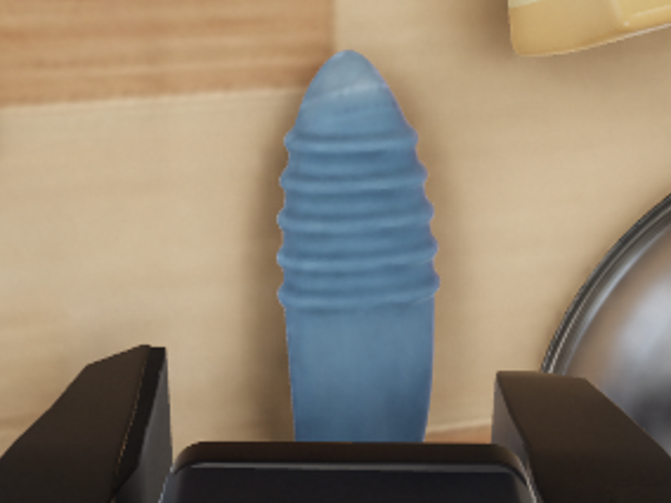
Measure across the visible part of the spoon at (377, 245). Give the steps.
Actual span: about 2.2 cm
Edge pixels: (281, 245), (438, 245)
Apparent span = 438 - 281 = 157 px
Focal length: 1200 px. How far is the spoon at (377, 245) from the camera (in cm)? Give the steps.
Depth = focal length * actual span / apparent span = 1200 * 2.2 / 157 = 16.8 cm
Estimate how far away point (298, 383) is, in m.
0.166
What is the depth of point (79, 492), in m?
0.123
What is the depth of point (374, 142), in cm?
15.8
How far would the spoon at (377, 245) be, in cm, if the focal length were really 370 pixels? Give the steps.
Depth = focal length * actual span / apparent span = 370 * 2.2 / 157 = 5.2 cm
